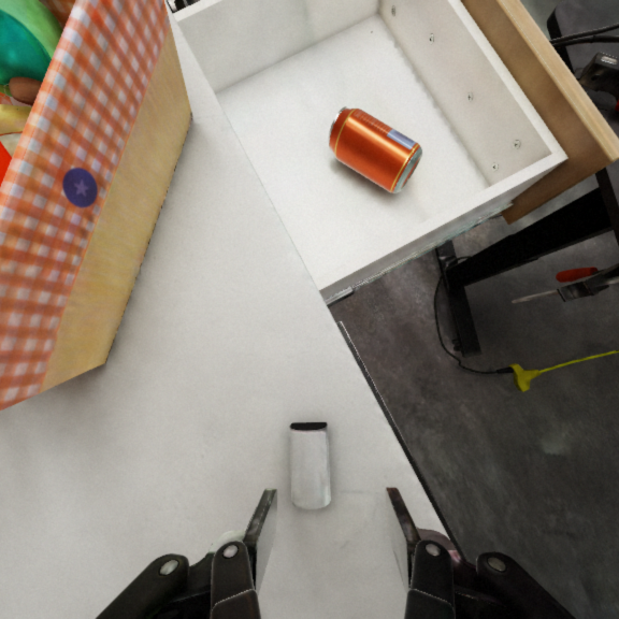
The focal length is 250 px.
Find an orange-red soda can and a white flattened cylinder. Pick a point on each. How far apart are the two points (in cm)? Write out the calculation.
Orange-red soda can: pixel (349, 147), depth ≈ 32.6 cm
White flattened cylinder: pixel (305, 443), depth ≈ 17.0 cm
Difference in the image plane ≈ 31.1 cm
Depth difference = 32.6 - 17.0 = 15.6 cm
Straight-line distance = √(difference in the image plane² + depth difference²) = √(31.1² + 15.6²) = 34.8 cm
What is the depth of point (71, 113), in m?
0.12
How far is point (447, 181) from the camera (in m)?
0.37
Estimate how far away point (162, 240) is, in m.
0.20
